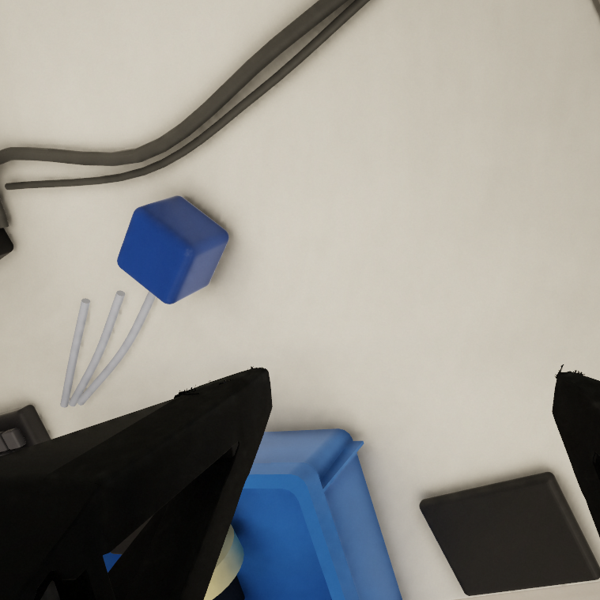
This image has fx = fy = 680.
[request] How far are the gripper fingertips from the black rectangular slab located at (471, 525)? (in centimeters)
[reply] about 27.9 centimetres
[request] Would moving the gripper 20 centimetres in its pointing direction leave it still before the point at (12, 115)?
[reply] yes
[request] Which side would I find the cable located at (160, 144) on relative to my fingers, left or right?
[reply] left
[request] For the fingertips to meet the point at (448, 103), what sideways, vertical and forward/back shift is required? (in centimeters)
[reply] right 1.8 centimetres; up 1.5 centimetres; forward 21.3 centimetres
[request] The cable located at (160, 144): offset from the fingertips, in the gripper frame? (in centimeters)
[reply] left 14.8 centimetres; down 2.3 centimetres; forward 26.5 centimetres
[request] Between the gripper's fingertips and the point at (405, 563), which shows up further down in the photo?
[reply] the point at (405, 563)
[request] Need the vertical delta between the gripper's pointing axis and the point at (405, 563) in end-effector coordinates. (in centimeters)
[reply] down 27.9 centimetres
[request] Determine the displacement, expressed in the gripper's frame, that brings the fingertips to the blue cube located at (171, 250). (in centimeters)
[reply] left 13.4 centimetres; down 7.1 centimetres; forward 21.8 centimetres
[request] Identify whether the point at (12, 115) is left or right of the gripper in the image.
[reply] left
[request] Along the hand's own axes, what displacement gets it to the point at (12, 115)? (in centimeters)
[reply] left 26.9 centimetres; down 2.2 centimetres; forward 32.4 centimetres
